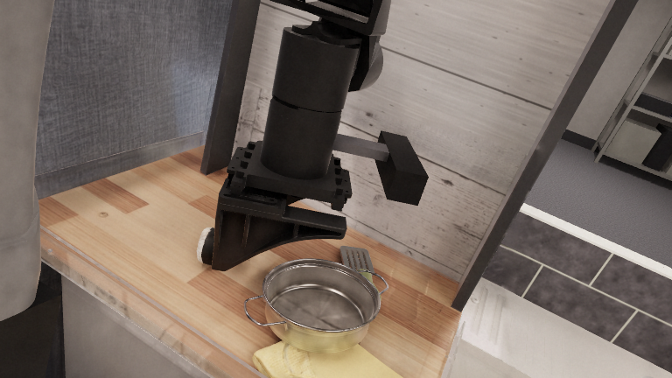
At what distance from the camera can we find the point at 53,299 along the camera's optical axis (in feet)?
0.404

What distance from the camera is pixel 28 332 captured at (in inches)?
4.69

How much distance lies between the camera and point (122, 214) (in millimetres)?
419

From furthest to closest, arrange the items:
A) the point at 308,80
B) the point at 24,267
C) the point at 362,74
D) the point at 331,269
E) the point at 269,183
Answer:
1. the point at 331,269
2. the point at 362,74
3. the point at 269,183
4. the point at 308,80
5. the point at 24,267

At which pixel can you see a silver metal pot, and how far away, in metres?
(330, 293), 0.395 metres

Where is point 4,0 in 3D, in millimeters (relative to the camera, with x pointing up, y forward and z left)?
(39, 88, 69)

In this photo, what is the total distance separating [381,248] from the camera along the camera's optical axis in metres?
0.494

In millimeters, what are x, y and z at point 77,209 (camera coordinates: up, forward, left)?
(-20, 407, 247)

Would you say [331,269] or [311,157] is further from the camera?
[331,269]

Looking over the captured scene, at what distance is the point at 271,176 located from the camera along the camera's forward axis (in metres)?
0.324

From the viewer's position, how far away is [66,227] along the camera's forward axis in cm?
38.2

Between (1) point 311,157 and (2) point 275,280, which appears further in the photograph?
(2) point 275,280

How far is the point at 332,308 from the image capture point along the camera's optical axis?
0.376 m

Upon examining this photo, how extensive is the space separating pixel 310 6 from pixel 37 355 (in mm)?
250

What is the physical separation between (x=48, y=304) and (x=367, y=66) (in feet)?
0.936

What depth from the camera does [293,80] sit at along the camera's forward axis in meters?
0.301

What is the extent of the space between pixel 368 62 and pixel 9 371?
0.300 m

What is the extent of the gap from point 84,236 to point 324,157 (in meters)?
0.229
